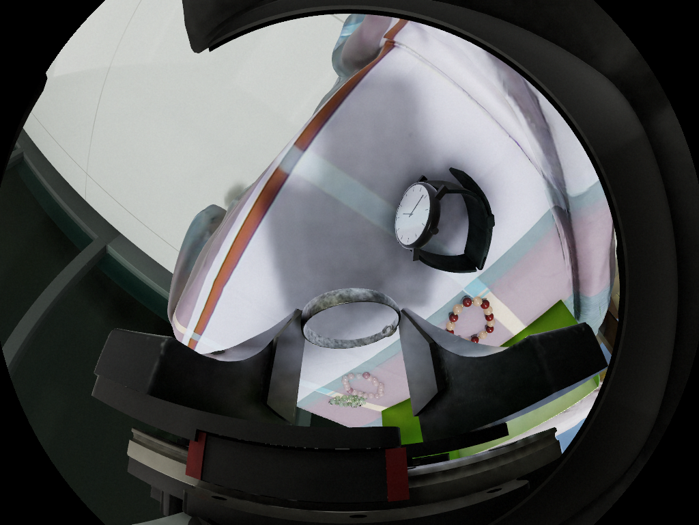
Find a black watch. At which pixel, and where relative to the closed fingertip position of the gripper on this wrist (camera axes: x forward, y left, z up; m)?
(421, 208), offset (-0.029, -0.034, 0.053)

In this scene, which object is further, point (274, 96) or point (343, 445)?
point (274, 96)

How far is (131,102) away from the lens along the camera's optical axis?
1.277 ft

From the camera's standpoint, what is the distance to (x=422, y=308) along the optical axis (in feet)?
0.61

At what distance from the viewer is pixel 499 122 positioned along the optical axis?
0.338 ft

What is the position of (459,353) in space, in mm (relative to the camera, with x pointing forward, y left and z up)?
(68, -34, -28)

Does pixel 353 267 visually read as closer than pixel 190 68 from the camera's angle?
Yes

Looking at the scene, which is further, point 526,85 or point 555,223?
point 555,223

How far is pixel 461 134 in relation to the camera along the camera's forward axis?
0.11m

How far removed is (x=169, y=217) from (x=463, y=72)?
807 millimetres

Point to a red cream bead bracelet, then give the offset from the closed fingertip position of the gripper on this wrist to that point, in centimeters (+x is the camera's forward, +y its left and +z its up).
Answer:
(488,312), offset (3.7, -11.5, -1.5)

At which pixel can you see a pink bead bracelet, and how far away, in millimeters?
(379, 391), 259 millimeters

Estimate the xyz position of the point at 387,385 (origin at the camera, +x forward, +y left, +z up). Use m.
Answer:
(0.261, -0.044, -0.143)

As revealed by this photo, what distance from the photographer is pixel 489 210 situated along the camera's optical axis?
11.9cm

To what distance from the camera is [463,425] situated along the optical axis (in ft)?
0.19

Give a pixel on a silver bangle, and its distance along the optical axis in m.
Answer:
(310, 312), 0.124 m

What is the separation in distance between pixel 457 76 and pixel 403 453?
143 mm

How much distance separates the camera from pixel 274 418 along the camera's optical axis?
86mm

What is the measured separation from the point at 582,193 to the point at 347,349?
22.0 centimetres

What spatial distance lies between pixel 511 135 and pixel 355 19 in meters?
0.25

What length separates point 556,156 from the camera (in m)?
0.09
